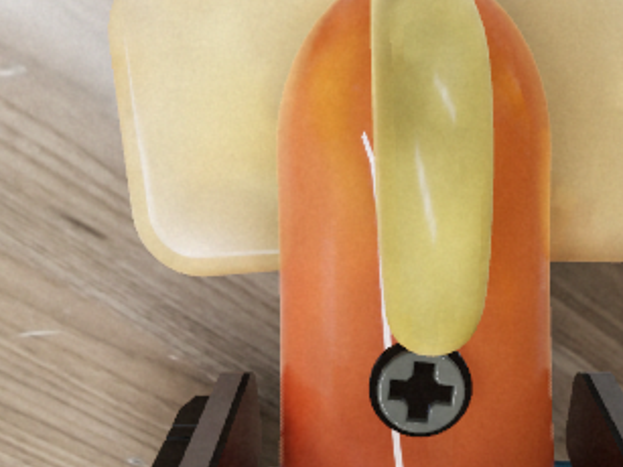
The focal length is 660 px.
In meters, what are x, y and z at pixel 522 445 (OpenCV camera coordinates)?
(0.039, 0.039, 0.113)

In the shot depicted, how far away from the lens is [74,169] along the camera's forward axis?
8.69 inches

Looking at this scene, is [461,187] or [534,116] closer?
[461,187]

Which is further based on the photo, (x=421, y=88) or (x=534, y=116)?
(x=534, y=116)

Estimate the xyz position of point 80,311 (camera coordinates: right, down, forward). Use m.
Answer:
(-0.080, 0.028, 0.239)

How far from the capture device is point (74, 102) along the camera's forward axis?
213mm

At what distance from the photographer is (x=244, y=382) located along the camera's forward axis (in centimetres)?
13.5

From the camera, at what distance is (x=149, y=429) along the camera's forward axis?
0.255 meters

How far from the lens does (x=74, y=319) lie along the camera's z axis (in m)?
0.241

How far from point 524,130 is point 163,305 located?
16.1 centimetres

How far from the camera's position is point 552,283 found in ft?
0.713

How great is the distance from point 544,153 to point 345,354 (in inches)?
1.89

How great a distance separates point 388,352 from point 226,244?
4.6cm

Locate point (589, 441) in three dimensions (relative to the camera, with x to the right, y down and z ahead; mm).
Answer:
(56, 42, 123)

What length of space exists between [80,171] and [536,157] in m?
0.157

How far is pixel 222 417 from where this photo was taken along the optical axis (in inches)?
4.90

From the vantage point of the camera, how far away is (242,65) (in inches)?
5.10

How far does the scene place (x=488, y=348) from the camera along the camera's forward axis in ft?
0.352

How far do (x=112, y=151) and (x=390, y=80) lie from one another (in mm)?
176

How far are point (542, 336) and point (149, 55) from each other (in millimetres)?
90
